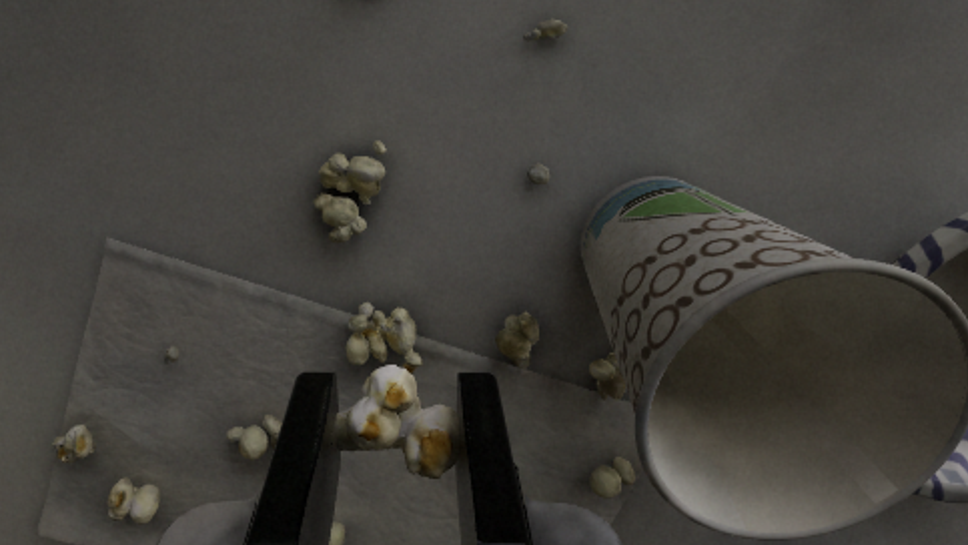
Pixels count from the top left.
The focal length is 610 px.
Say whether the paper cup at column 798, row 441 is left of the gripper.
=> no
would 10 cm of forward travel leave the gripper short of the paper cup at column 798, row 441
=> no
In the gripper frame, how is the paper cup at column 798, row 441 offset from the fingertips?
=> 12.8 cm to the right, 6.5 cm down, 6.6 cm forward
